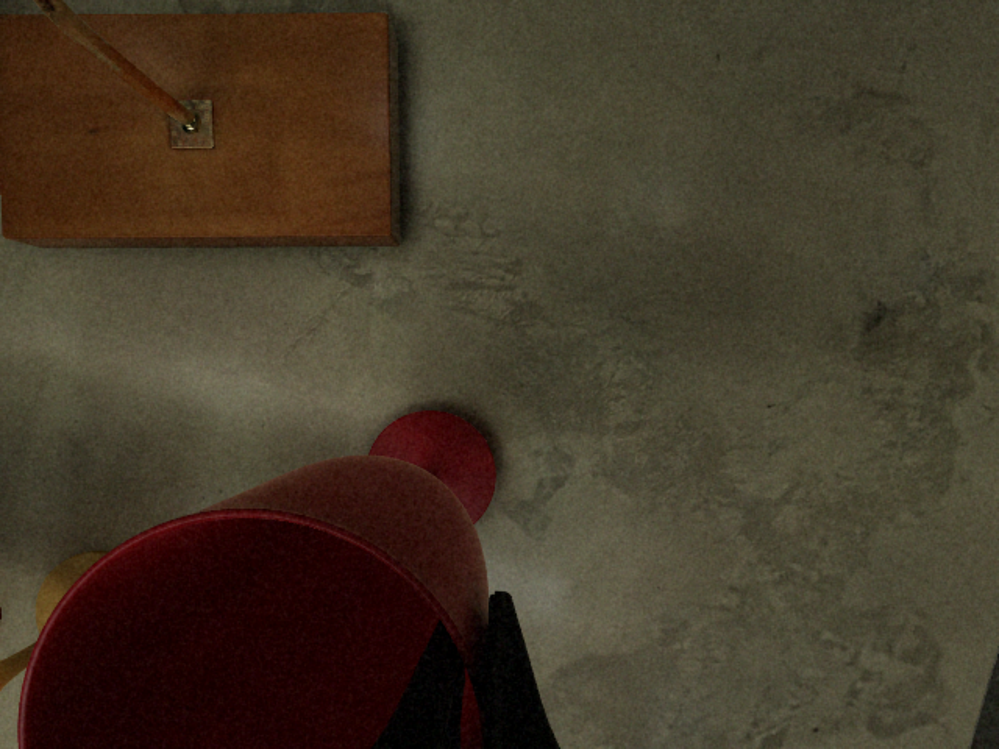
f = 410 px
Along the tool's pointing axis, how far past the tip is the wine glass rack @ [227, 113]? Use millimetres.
192

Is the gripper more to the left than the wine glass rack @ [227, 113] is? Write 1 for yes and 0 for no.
0

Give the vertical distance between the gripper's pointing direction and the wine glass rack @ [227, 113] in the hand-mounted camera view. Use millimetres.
130 up

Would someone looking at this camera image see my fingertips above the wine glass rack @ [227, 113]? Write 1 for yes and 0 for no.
0

